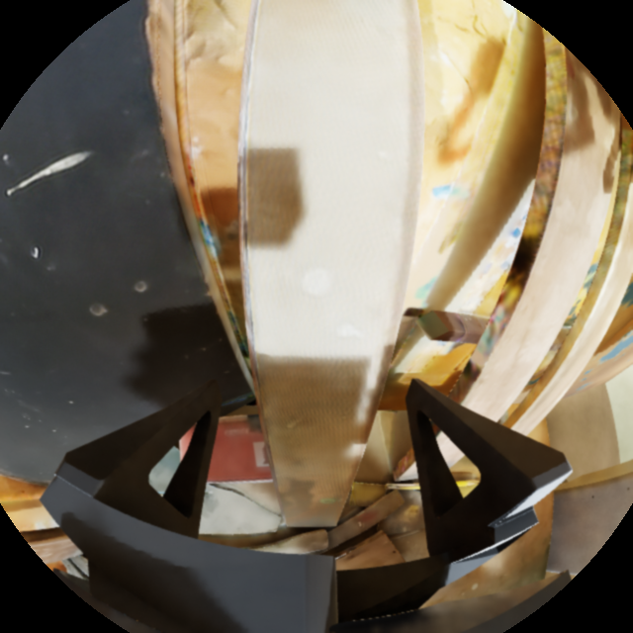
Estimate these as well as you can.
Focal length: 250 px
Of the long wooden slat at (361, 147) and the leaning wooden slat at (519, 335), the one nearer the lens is the long wooden slat.
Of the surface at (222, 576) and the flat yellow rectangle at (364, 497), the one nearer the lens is the surface at (222, 576).
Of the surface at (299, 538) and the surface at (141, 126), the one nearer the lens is the surface at (141, 126).
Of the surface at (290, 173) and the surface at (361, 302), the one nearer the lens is the surface at (290, 173).
